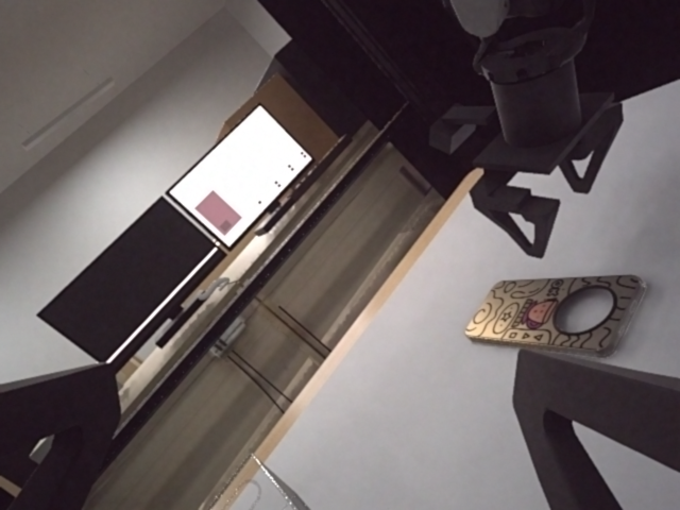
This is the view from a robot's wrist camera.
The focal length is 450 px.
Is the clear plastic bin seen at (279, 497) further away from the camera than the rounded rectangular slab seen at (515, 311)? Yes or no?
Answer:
Yes
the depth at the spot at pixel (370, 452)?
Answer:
47.6 cm
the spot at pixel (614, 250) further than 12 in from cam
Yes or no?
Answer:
Yes
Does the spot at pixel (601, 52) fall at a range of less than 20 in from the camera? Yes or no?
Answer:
No
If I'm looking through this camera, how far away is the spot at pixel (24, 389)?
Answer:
7.2 cm
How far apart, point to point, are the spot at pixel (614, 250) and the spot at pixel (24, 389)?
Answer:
46.9 cm
